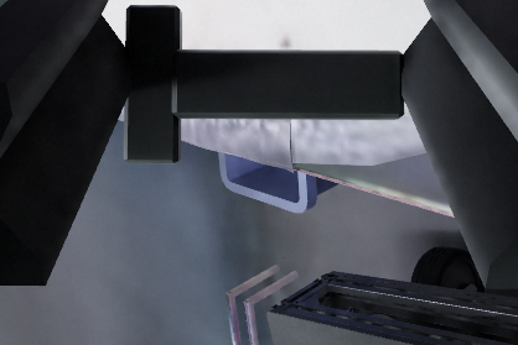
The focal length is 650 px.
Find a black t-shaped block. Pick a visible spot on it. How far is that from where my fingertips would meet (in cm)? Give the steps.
Where the fingertips would meet: at (266, 12), depth ≈ 10.2 cm
Black t-shaped block: at (156, 46), depth ≈ 10.1 cm
Forward = object depth - fingertip depth = 10.1 - 10.2 = -0.1 cm
Right of the fingertips ≈ -1.7 cm
Down from the fingertips ≈ 0.5 cm
Straight-line distance = √(forward² + right² + down²) = √((-0.1)² + (-1.7)² + 0.5²) = 1.8 cm
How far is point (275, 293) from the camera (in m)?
1.451
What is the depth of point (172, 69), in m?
0.101
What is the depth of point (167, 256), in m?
1.746
